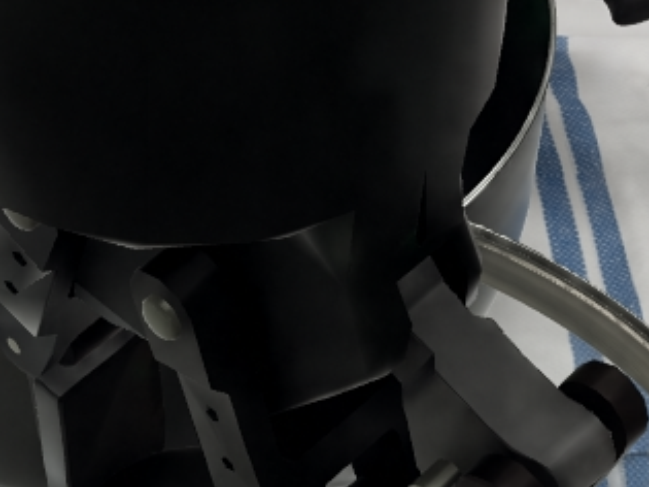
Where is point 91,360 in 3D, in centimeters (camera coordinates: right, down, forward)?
(-3.7, 1.9, 30.9)

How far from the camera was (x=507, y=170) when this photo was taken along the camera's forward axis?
516mm

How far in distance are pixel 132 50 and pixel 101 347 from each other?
0.131 meters

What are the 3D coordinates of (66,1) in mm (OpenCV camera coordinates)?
(-24, -23, 182)

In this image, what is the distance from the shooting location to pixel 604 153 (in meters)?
0.651

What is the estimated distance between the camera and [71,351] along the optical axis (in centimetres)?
30.1

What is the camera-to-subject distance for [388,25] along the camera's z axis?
0.192 metres

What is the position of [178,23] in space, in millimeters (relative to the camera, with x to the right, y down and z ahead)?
(-14, -21, 183)

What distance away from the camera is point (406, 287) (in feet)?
0.748

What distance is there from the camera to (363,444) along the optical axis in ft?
0.867

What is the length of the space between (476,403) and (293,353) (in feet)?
0.086

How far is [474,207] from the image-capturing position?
0.505 m

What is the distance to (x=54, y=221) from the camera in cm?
20.7

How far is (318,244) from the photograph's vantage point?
8.57 inches
